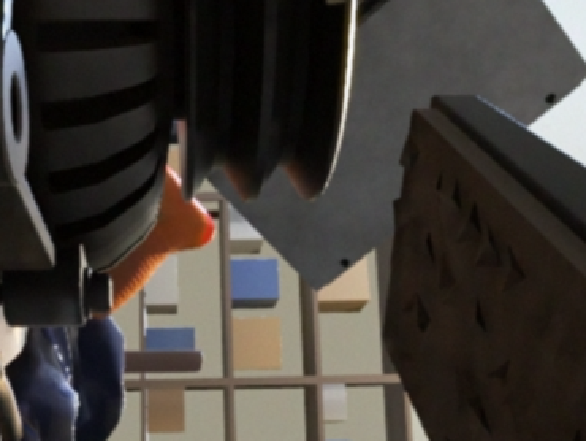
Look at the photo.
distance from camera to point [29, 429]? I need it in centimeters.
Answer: 55 cm
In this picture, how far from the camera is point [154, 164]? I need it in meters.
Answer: 0.19 m
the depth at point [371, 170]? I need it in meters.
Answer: 0.38 m
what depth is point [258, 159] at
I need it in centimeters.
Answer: 20 cm
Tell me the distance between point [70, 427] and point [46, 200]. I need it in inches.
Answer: 17 in
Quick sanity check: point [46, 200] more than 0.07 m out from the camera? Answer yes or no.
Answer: yes
